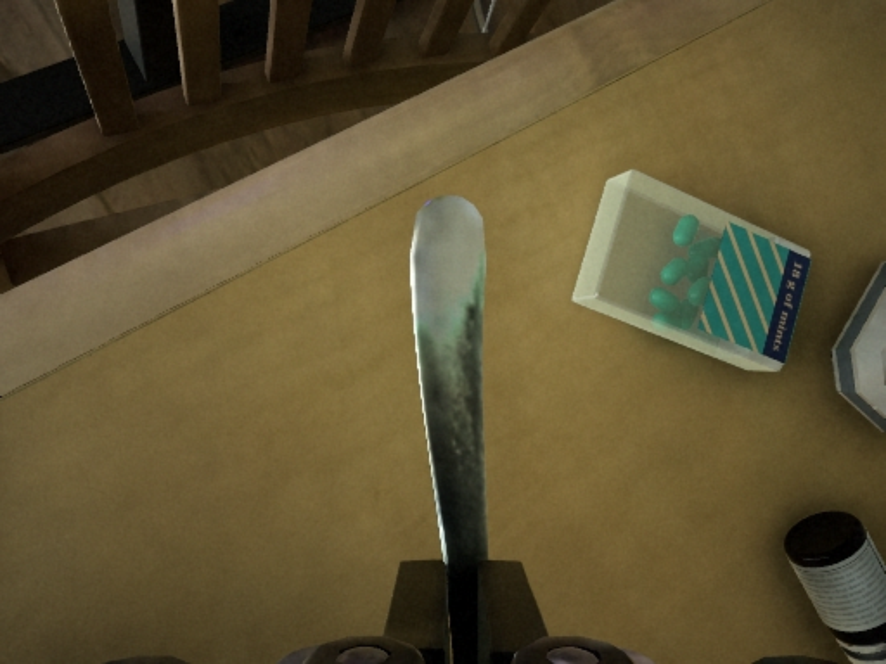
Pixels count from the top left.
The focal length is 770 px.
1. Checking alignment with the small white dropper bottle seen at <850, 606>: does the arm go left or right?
right
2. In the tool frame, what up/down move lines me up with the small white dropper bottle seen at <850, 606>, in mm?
down by 41
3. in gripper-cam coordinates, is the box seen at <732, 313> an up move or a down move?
up
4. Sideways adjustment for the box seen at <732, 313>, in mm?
right by 89
